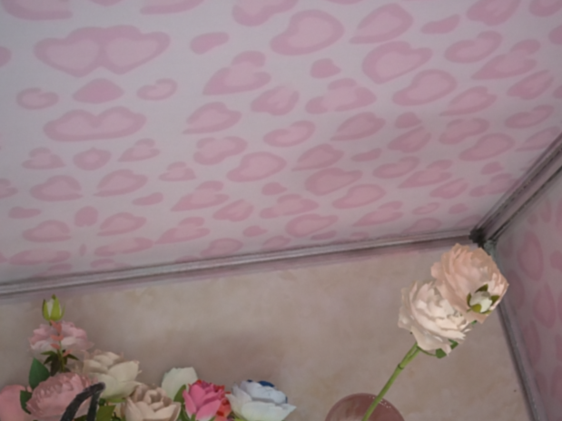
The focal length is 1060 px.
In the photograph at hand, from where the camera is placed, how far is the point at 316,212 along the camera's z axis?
4.602 feet

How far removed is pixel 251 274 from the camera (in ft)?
4.738

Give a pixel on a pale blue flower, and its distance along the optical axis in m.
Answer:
[245,403], 1.269 m

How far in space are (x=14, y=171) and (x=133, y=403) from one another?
1.014 feet

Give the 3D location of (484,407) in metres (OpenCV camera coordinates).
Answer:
(0.277, 0.269, 1.434)

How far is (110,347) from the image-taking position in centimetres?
136.0

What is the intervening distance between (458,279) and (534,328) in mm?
588

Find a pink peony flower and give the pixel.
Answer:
(47, 396)

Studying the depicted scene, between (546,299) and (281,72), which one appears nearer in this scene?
(281,72)

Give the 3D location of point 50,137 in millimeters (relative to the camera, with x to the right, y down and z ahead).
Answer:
(-236, -75, 1083)

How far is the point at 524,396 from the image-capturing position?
1.471 m

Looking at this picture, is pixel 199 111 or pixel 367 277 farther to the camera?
pixel 367 277

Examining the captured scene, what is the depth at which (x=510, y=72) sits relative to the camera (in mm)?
1155

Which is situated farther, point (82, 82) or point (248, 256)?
point (248, 256)

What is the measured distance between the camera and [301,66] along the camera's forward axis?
106.3 cm

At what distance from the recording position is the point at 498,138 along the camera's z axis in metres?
1.305

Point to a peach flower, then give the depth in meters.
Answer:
(478, 280), 0.971 meters

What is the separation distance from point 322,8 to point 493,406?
2.272ft

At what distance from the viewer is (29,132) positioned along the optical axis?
3.499 feet

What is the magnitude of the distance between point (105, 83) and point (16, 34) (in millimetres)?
119
